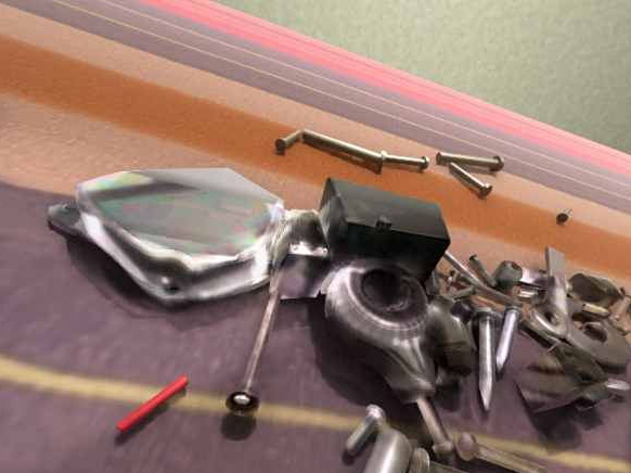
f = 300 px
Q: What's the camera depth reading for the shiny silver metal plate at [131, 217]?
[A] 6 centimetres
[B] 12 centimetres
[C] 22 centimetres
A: [A] 6 centimetres
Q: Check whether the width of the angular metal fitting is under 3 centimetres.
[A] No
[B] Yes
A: [B] Yes
